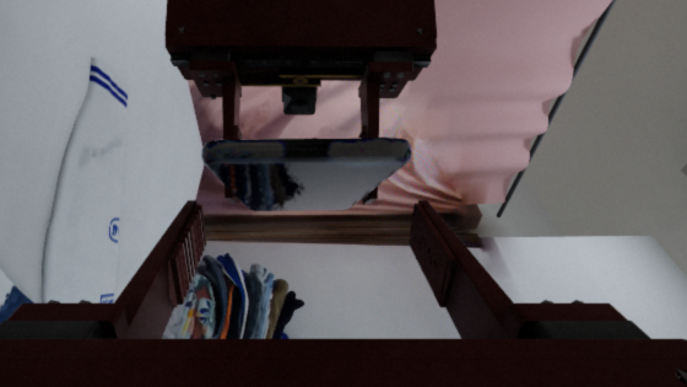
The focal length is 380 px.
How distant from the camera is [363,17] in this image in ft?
0.746

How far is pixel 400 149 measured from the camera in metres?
0.130

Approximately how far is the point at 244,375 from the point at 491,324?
0.071 metres

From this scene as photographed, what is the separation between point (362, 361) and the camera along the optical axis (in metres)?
0.077

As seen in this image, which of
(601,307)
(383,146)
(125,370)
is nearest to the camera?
(125,370)

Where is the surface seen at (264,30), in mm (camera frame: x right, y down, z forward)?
(-48, -97, 218)

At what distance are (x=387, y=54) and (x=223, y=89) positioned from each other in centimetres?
10.0

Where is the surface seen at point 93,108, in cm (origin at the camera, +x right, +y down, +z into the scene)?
(-35.9, -12.2, 49.9)

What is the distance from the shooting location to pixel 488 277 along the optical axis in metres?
0.125

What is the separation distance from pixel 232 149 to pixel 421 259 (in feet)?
0.293

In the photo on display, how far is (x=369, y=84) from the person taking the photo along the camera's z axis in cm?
23.2

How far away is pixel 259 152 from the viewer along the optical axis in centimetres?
12.3

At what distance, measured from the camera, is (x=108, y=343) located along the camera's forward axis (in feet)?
0.245

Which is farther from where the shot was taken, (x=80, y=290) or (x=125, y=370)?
(x=80, y=290)

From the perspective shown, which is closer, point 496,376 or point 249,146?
point 496,376

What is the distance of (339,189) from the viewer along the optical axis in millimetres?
189

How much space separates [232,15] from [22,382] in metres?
0.208
